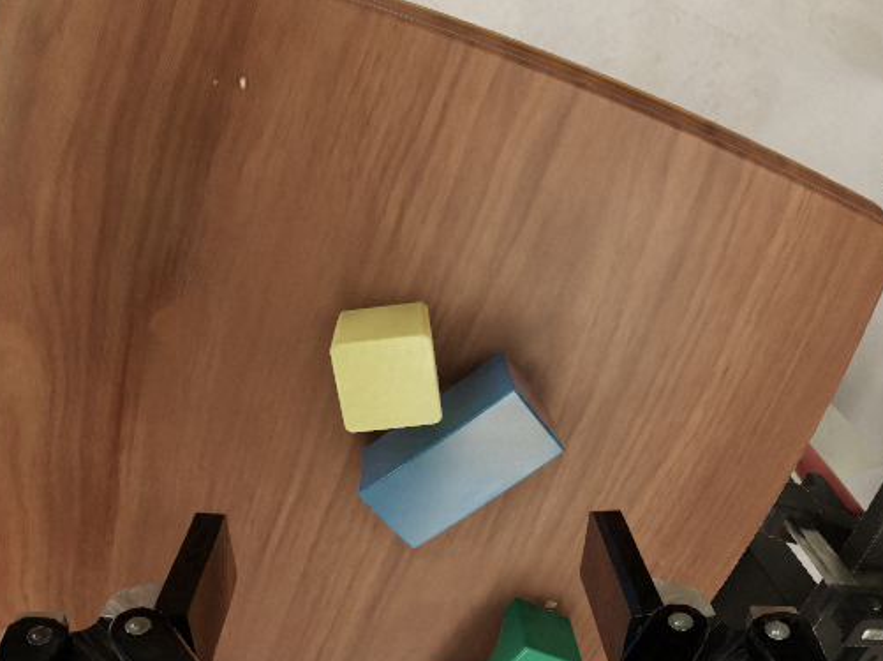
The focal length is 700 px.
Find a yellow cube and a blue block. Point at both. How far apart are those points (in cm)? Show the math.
Yellow cube: pixel (385, 372), depth: about 19.6 cm
Blue block: pixel (489, 457), depth: about 20.3 cm
Gap in the image plane: about 4.2 cm
Depth gap = 20.3 - 19.6 = 0.7 cm
Straight-line distance = sqrt(gap in the image plane^2 + depth gap^2) = sqrt(4.2^2 + 0.7^2) = 4.3 cm
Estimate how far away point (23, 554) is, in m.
0.25
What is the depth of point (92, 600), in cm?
25.7
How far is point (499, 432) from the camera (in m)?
0.20
